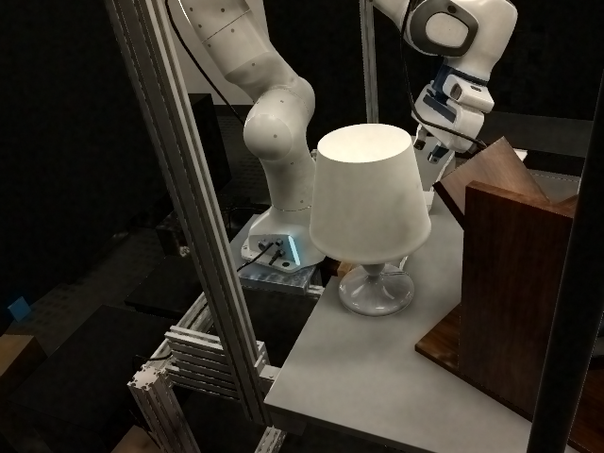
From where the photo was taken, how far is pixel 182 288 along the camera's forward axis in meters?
2.008

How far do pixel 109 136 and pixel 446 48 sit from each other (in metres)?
1.092

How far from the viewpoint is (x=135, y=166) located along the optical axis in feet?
5.293

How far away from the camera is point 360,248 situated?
69.3cm

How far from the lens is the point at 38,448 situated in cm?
169.7

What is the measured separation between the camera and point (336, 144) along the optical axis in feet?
2.297

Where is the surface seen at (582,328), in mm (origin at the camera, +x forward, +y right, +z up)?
(203, 118, -43)

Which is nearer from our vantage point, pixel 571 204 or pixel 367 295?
pixel 571 204

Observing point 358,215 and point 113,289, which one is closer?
point 358,215

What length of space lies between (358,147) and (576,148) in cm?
52.2

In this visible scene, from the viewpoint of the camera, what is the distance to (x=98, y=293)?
2389 millimetres

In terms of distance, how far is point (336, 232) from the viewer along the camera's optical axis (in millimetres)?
700

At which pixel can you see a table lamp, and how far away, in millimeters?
[360,182], 655 millimeters

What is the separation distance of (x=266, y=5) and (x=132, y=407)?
1.340 meters

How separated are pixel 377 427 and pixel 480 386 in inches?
5.94

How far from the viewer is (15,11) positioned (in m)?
1.191

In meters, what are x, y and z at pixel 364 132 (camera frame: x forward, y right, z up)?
(0.724, 0.094, 0.140)

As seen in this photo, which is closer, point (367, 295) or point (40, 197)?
point (367, 295)
